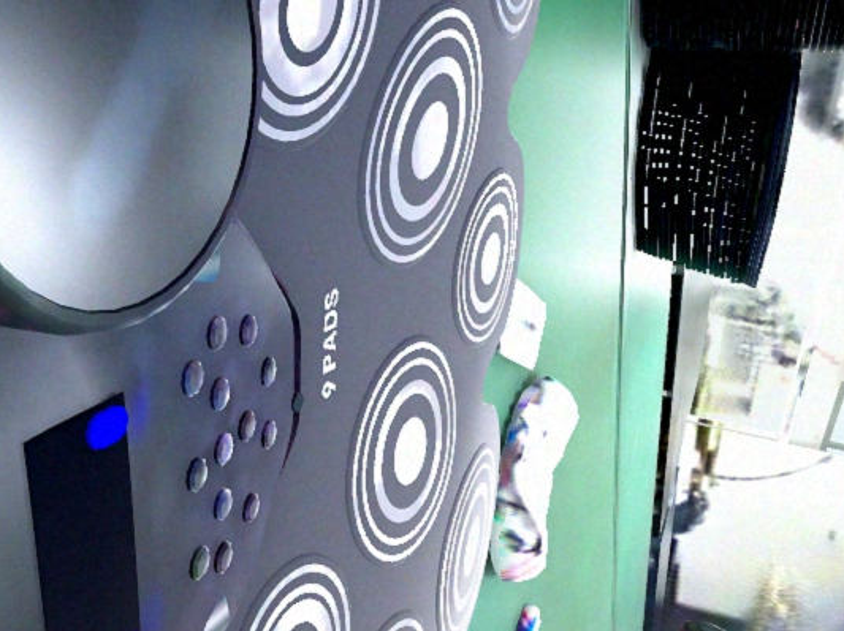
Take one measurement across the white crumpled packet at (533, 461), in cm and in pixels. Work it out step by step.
Physical size ≈ 14.4 cm
Edge pixels: (508, 581), (552, 377)
Apparent size = √((552 − 508)² + (581 − 377)²) = 209 px
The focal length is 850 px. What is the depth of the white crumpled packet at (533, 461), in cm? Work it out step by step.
Distance = focal length × physical size / apparent size = 850 × 14.4 / 209 = 58.6 cm
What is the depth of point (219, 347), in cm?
19.3
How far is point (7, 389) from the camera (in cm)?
13.6
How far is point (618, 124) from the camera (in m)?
0.73
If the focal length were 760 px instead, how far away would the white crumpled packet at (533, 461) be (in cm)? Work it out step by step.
Distance = focal length × physical size / apparent size = 760 × 14.4 / 209 = 52.4 cm
